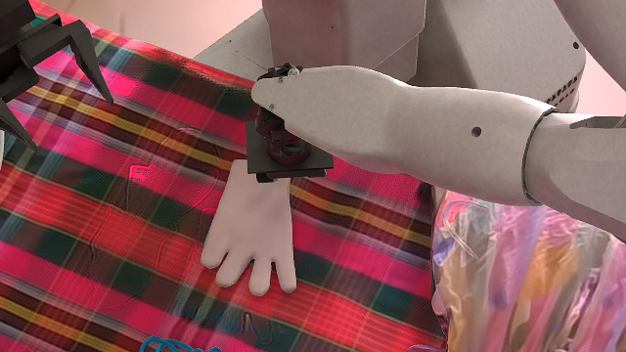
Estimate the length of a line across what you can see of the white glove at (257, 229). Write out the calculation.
Physical span ≈ 10.2 cm
Edges: (214, 218), (292, 238)
Span in the image = √((292 - 214)² + (238 - 218)²) = 81 px
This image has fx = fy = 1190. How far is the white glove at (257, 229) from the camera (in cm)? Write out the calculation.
Depth = focal length × physical span / span in the image = 1190 × 10.2 / 81 = 149.9 cm
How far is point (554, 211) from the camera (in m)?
1.332
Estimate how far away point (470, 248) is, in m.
1.334
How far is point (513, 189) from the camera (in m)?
1.092
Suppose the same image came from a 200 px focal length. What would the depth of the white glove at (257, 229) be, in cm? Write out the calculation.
Depth = focal length × physical span / span in the image = 200 × 10.2 / 81 = 25.2 cm
